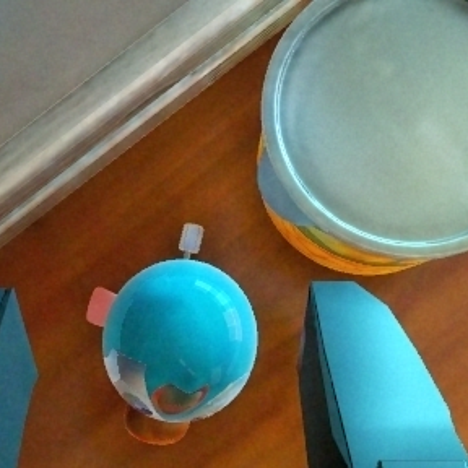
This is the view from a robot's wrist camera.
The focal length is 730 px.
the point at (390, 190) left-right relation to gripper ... right
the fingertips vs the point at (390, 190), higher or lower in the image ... lower
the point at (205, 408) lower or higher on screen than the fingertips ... lower
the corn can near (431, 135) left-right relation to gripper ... right
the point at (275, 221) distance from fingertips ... 3.3 in
